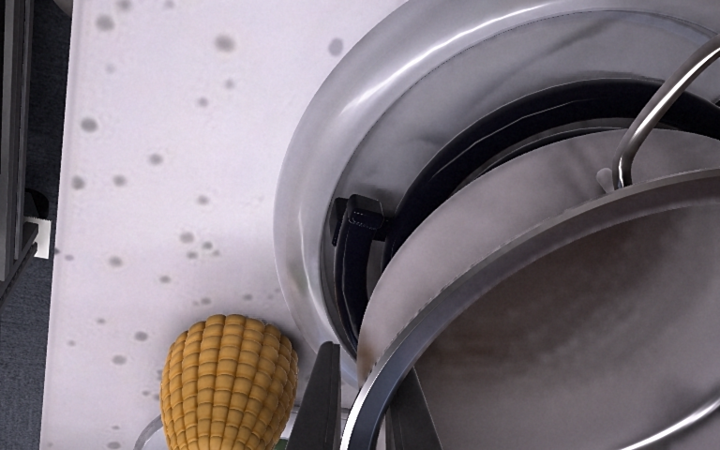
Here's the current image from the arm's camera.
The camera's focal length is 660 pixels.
estimated 3D distance, the yellow corn seen at column 237, row 389 to the spot at column 174, row 229 (millimeters): 40
estimated depth of the yellow corn seen at column 237, row 389 (millimeters): 152
range to the spot at column 596, row 57 (millimeters): 137
the spot at column 131, row 52-the spot at column 174, row 229 closer to camera: spot at column 131, row 52
the spot at column 354, row 157 observed depth (millimeters): 143
the spot at column 562, row 24 distance from viewpoint (millimeters): 132
the spot at column 474, row 21 camera depth (millimeters): 123
the spot at column 472, row 410 range from camera (millimeters): 132
